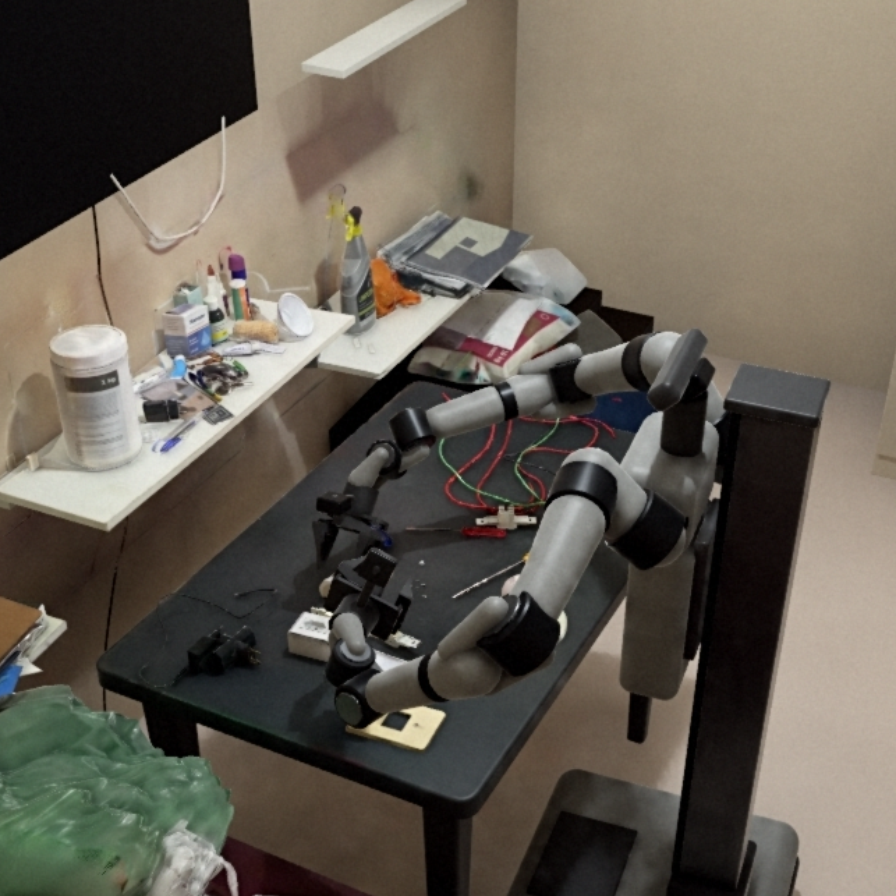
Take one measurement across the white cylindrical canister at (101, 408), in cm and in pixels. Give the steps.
True size ~ 12.1 cm
Edges: (60, 415), (135, 403)
Size in pixels = sqrt((135 - 60)**2 + (415 - 403)**2) = 76 px
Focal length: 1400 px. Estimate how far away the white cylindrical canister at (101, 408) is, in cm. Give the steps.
Depth = focal length * true size / size in pixels = 1400 * 12.1 / 76 = 222.9 cm
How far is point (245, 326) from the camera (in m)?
2.77
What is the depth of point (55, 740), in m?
1.99
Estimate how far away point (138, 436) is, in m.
2.42
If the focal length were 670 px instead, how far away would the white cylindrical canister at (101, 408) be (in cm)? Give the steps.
Depth = focal length * true size / size in pixels = 670 * 12.1 / 76 = 106.7 cm
